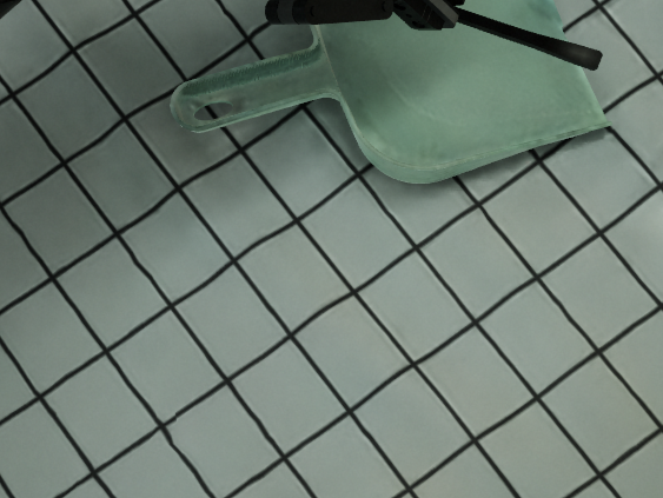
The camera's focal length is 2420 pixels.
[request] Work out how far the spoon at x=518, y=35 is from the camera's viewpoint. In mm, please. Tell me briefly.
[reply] Its depth is about 1141 mm.
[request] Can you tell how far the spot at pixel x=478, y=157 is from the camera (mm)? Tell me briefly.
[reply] Roughly 1155 mm from the viewpoint.
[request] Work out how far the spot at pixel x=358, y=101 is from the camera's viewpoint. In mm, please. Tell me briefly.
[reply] Roughly 1194 mm from the viewpoint.
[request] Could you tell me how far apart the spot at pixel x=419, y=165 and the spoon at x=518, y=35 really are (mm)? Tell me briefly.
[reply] Roughly 77 mm in a straight line.
